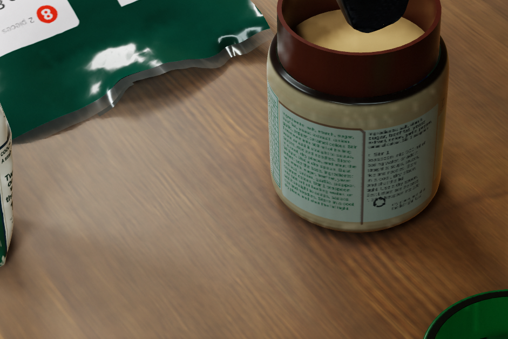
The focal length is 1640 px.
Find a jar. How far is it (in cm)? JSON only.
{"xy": [340, 170], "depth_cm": 59.7}
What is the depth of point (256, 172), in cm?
65.1
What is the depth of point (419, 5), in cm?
60.9
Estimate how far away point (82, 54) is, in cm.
70.4
